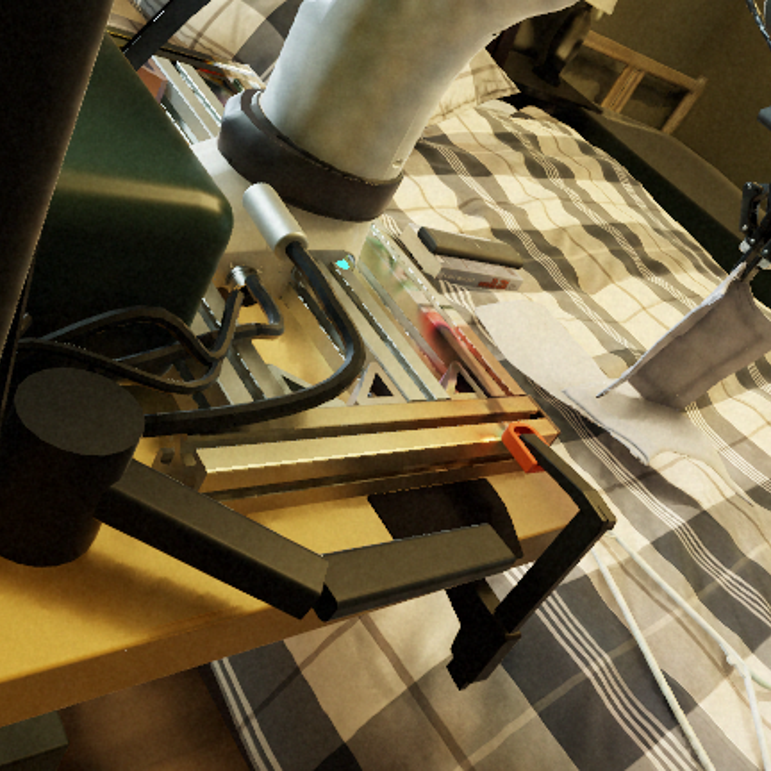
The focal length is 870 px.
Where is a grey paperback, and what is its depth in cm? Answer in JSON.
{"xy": [491, 279], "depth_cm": 128.2}
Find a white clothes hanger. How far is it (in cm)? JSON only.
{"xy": [748, 675], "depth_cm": 84.3}
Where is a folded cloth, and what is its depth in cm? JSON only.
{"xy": [686, 363], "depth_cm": 110.5}
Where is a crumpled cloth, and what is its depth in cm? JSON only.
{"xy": [511, 320], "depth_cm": 120.0}
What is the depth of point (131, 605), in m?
0.371
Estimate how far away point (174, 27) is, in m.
0.574
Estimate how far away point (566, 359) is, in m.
1.208
